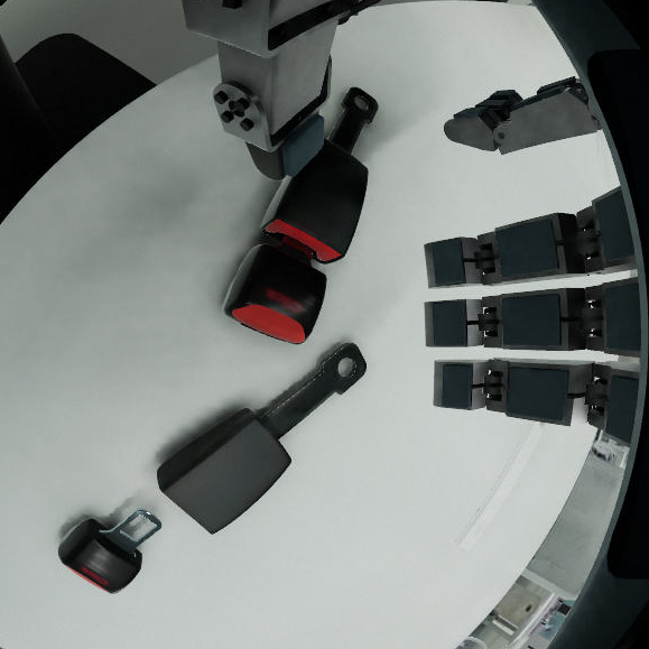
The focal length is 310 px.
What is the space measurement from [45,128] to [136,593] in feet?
1.772

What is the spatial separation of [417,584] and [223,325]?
0.430 meters

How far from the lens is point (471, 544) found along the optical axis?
1.179 ft

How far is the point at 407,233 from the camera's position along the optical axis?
242 mm

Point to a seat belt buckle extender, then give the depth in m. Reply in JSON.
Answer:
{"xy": [100, 547], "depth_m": 0.123}

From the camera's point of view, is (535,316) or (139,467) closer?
(535,316)

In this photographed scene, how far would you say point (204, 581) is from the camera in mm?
180

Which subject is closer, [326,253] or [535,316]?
[535,316]

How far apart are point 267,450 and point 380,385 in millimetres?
107

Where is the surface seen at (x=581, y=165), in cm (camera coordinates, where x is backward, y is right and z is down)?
(-51.7, 64.8, -39.9)

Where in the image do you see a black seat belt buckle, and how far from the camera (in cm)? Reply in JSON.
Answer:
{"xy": [239, 464], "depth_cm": 16.1}

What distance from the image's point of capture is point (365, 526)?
24.9 centimetres

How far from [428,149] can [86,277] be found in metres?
0.295

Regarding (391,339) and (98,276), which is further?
(391,339)

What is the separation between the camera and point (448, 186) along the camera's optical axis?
26.5 centimetres

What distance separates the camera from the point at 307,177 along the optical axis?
0.165 meters

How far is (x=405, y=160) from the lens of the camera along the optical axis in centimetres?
23.8

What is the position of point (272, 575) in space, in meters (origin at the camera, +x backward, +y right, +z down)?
(-0.208, -0.044, 0.222)

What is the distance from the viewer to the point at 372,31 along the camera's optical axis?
0.215 metres
